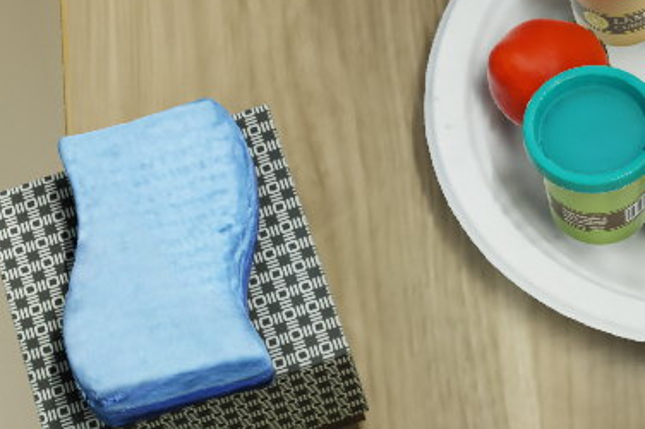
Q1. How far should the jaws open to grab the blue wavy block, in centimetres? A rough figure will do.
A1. Width-wise, the blue wavy block comes in at 6 cm.

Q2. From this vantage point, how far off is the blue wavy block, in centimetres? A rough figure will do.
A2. In camera coordinates, the blue wavy block has a depth of 111 cm.

